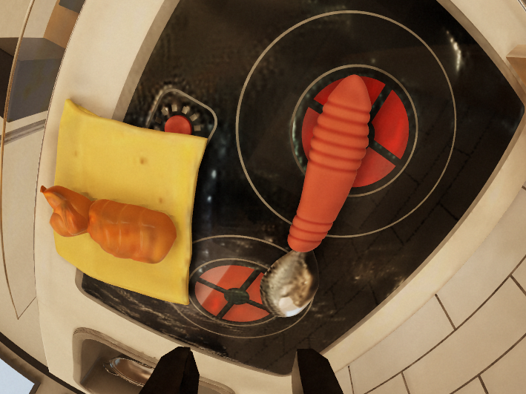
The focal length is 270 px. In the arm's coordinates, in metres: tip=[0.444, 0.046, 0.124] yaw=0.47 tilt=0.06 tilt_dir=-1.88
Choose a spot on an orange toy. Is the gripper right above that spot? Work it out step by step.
Orange toy: pixel (156, 230)
Spot straight below the gripper: (252, 279)
Error right in the picture ≈ -0.041 m
Error up in the picture ≈ 0.043 m
Picture right, in the arm's axes = (cos(yaw), sin(yaw)) = (cos(0.47), sin(0.47)) = (0.892, 0.453)
Picture up, in the arm's axes = (-sin(yaw), cos(yaw)) = (-0.453, 0.892)
Move = error right × picture right + error up × picture up = -0.041 × (0.892, 0.453) + 0.043 × (-0.453, 0.892) = (-0.056, 0.020) m
New position = tip + move = (0.444, 0.046) + (-0.056, 0.020) = (0.388, 0.066) m
Distance to move = √((-0.056)² + 0.020²) = 0.059 m
Lined up (within 0.02 m)? 0.059 ≥ 0.02, so no
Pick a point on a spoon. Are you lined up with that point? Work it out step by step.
Spoon: pixel (348, 130)
Spot straight below the gripper: (252, 279)
Error right in the picture ≈ 0.038 m
Error up in the picture ≈ 0.088 m
Picture right, in the arm's axes = (cos(yaw), sin(yaw)) = (cos(0.47), sin(0.47)) = (0.892, 0.453)
Picture up, in the arm's axes = (-sin(yaw), cos(yaw)) = (-0.453, 0.892)
Move = error right × picture right + error up × picture up = 0.038 × (0.892, 0.453) + 0.088 × (-0.453, 0.892) = (-0.006, 0.096) m
New position = tip + move = (0.444, 0.046) + (-0.006, 0.096) = (0.438, 0.142) m
Distance to move = √((-0.006)² + 0.096²) = 0.096 m
Lined up (within 0.02 m)? 0.096 ≥ 0.02, so no
